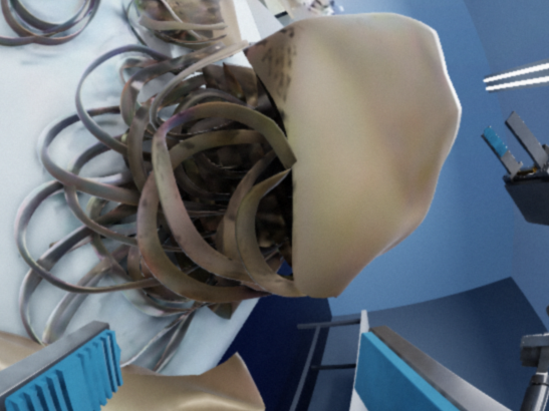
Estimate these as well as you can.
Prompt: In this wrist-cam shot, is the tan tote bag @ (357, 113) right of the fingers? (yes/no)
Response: yes

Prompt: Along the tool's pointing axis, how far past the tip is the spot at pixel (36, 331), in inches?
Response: 5.0 inches ahead.

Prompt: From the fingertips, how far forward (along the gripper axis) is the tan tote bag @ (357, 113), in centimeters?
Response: About 16.1 centimeters.

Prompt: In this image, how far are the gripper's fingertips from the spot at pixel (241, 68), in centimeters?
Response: About 38.8 centimeters.

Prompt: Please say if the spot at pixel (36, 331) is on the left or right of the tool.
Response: Left for the spot at pixel (36, 331).

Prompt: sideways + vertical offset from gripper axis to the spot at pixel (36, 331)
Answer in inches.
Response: You'd move 8.2 inches to the left and 3.0 inches down.

